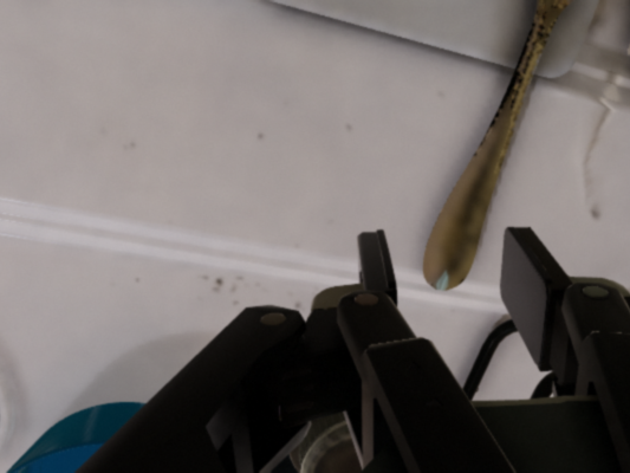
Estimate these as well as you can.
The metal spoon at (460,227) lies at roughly twenty-seven centimetres from the camera.
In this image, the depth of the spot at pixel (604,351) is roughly ten centimetres.
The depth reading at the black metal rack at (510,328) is thirty-one centimetres.
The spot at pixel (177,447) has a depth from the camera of nine centimetres.
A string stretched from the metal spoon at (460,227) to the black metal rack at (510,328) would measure eight centimetres.
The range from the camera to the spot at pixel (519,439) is nine centimetres.
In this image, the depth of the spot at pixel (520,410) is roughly ten centimetres.
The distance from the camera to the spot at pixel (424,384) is nine centimetres.
